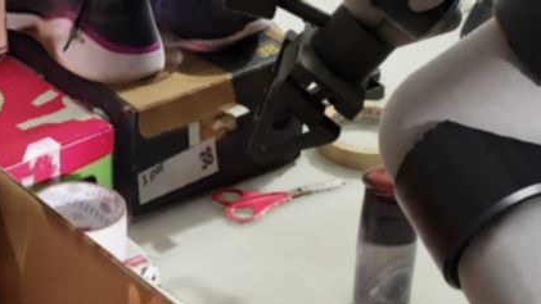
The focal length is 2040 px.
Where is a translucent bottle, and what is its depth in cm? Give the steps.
Position in the image: (393, 280)
Edges: (353, 283), (412, 286)
Span in pixels = √((412 − 353)² + (286 − 283)²) = 59 px
Actual span ≈ 4.7 cm
Depth = focal length × actual span / span in pixels = 2040 × 4.7 / 59 = 162.5 cm
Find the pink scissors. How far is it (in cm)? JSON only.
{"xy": [260, 203], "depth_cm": 178.9}
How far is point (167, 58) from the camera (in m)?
1.782
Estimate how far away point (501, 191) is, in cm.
100.2
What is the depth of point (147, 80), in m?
1.748
